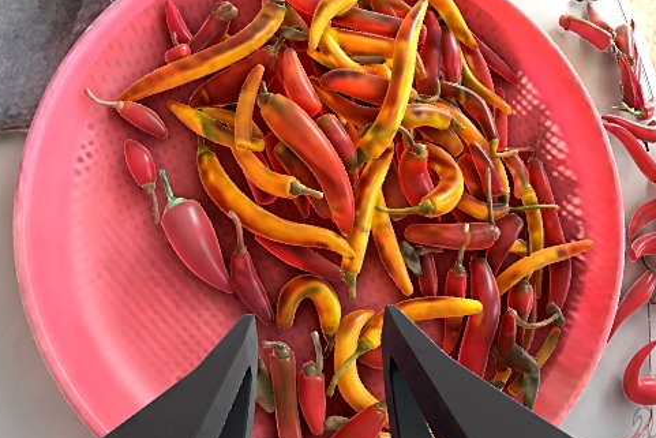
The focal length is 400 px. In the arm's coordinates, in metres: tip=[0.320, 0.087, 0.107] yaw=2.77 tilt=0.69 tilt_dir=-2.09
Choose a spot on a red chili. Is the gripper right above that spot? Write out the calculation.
Red chili: pixel (194, 250)
Spot straight below the gripper: (294, 308)
Error right in the picture ≈ -0.052 m
Error up in the picture ≈ 0.028 m
Picture right, in the arm's axes = (cos(yaw), sin(yaw)) = (cos(2.77), sin(2.77)) = (-0.932, 0.363)
Picture up, in the arm's axes = (-sin(yaw), cos(yaw)) = (-0.363, -0.932)
Move = error right × picture right + error up × picture up = -0.052 × (-0.932, 0.363) + 0.028 × (-0.363, -0.932) = (0.038, -0.045) m
Goal = tip + move = (0.320, 0.087) + (0.038, -0.045) = (0.358, 0.042) m
Length of the move = √(0.038² + (-0.045)²) = 0.059 m
Lined up (within 0.02 m)? 0.059 ≥ 0.02, so no
